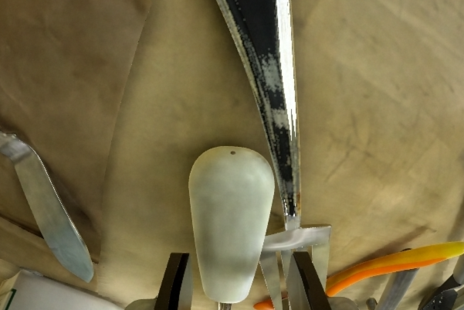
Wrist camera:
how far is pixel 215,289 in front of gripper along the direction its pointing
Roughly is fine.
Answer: Pixel 215,289: 0.01 m.
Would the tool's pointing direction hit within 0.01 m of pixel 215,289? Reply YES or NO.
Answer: NO
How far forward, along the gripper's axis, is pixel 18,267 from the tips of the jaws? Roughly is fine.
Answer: Pixel 18,267 is 0.04 m ahead.
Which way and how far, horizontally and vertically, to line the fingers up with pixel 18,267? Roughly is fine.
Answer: About 0.19 m to the left and 0.05 m down.
